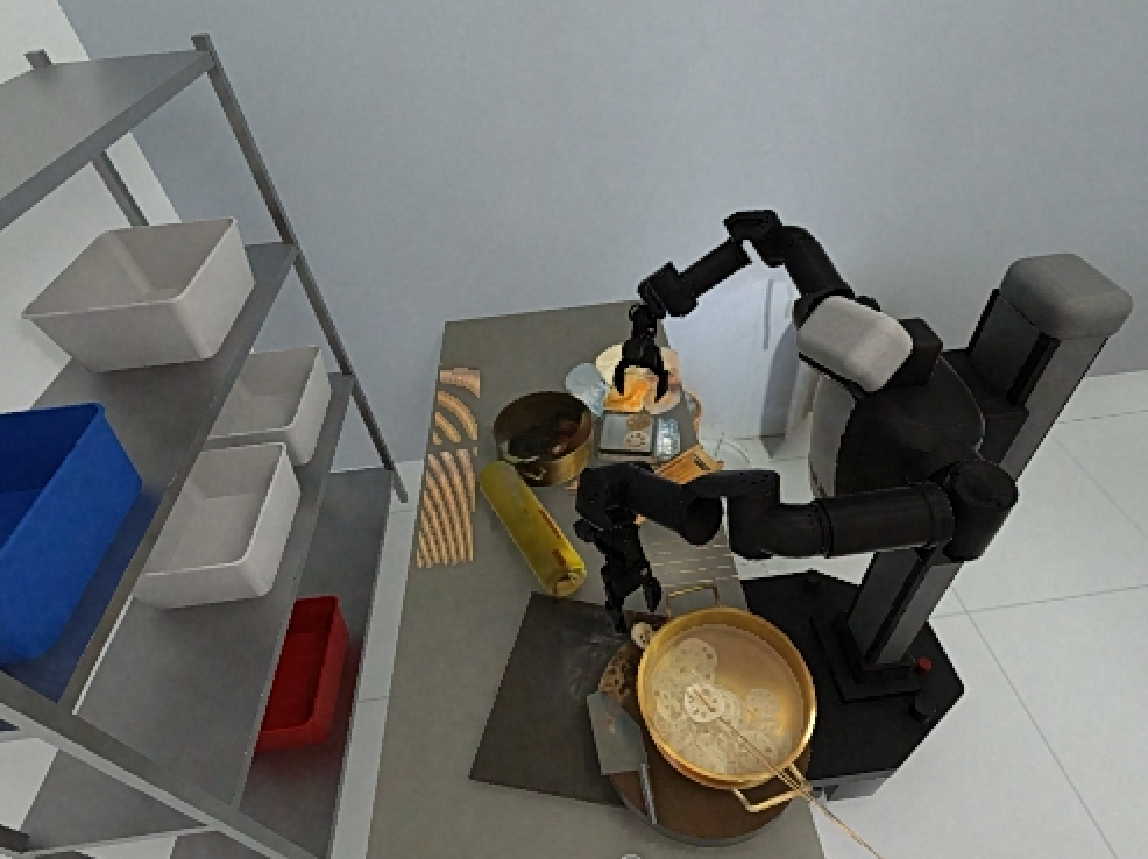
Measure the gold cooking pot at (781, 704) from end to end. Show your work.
True size ≈ 30.9 cm
Endpoints: (684, 774), (780, 630)
Size in the image = √((780 - 684)² + (774 - 630)²) = 173 px
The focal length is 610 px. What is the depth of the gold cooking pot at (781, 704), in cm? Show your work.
Distance from the camera = focal length · true size / size in the image = 610 · 30.9 / 173 = 109.0 cm
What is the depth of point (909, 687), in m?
1.63
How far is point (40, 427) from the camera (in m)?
1.05
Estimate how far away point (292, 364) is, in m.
2.03
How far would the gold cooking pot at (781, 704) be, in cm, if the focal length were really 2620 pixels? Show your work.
Distance from the camera = focal length · true size / size in the image = 2620 · 30.9 / 173 = 468.0 cm
